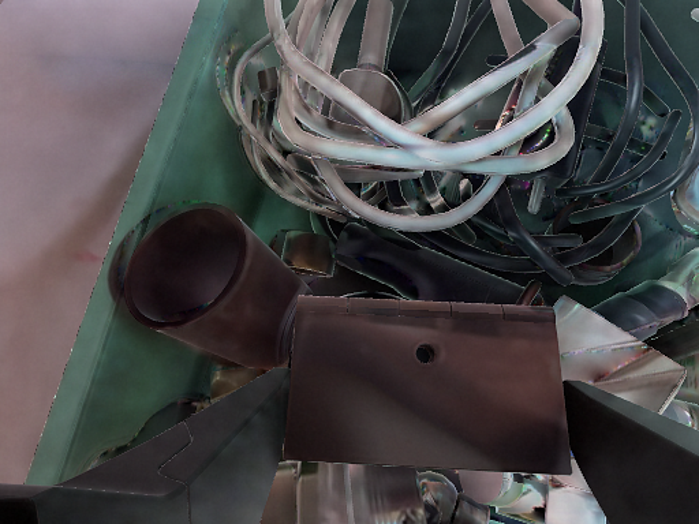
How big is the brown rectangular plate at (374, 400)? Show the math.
Physical size: about 6.6 cm
Opposite edges: (290, 377), (563, 391)
Size in pixels = sqrt((563 - 290)^2 + (391 - 377)^2) = 273 px
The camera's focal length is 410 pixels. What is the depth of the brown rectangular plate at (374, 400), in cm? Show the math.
Distance = focal length * physical size / size in pixels = 410 * 6.6 / 273 = 9.9 cm
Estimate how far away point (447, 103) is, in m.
0.147
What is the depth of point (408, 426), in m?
0.098
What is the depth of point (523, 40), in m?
0.215
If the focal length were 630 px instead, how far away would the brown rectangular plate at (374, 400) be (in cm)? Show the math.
Distance = focal length * physical size / size in pixels = 630 * 6.6 / 273 = 15.2 cm
